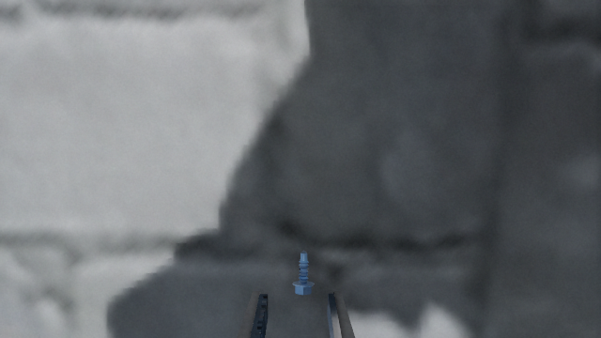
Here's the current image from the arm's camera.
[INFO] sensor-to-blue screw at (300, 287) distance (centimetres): 17
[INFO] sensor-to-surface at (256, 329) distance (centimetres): 14
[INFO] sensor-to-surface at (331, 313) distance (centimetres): 16
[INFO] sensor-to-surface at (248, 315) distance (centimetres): 15
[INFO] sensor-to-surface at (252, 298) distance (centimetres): 17
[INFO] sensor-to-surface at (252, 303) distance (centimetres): 16
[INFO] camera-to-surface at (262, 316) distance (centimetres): 15
